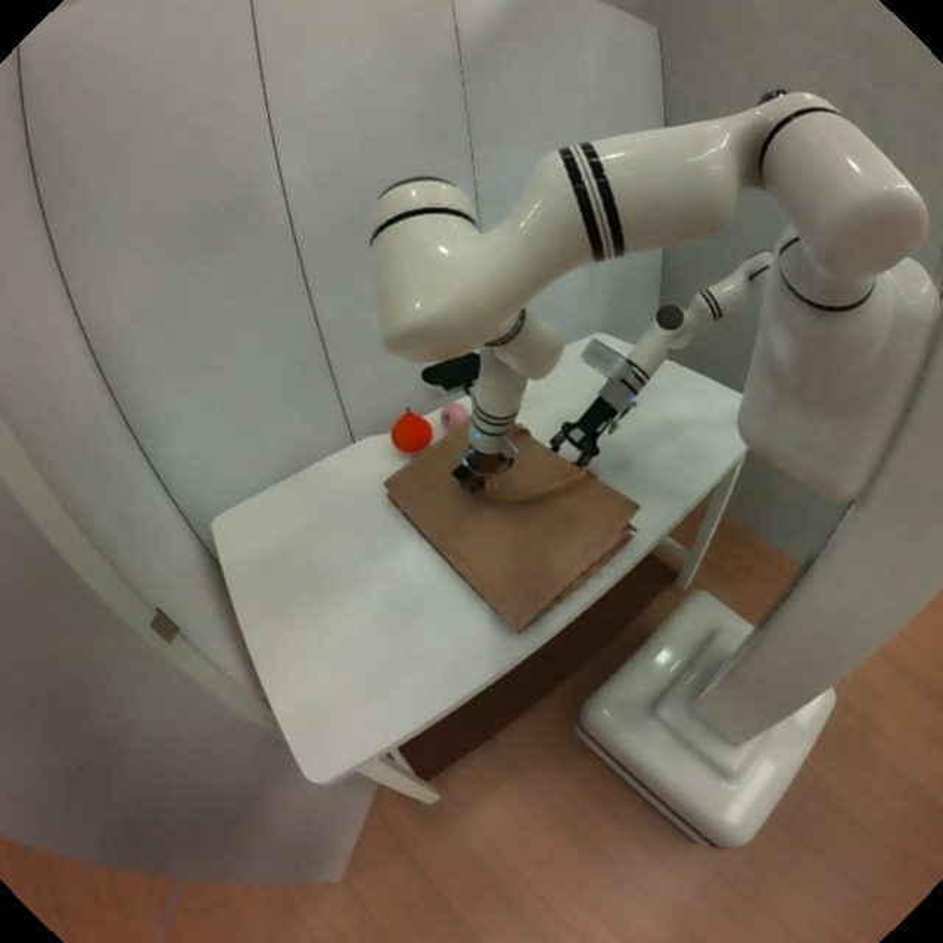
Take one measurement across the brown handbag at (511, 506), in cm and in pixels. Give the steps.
True size ~ 25.5 cm
Edge pixels: (451, 566), (562, 458)
Size in pixels = sqrt((562 - 451)**2 + (566 - 458)**2) = 155 px
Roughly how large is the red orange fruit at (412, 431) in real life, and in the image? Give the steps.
True size ~ 8.1 cm
Edge pixels: (399, 450), (423, 418)
Size in pixels = sqrt((423 - 399)**2 + (450 - 418)**2) = 40 px
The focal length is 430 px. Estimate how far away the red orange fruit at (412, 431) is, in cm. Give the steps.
Depth = focal length * true size / size in pixels = 430 * 8.1 / 40 = 87.1 cm
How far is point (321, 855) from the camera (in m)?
0.68
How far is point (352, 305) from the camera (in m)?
0.77
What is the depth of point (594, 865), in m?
0.74
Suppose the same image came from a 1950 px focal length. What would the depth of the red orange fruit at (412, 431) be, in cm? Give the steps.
Depth = focal length * true size / size in pixels = 1950 * 8.1 / 40 = 394.9 cm
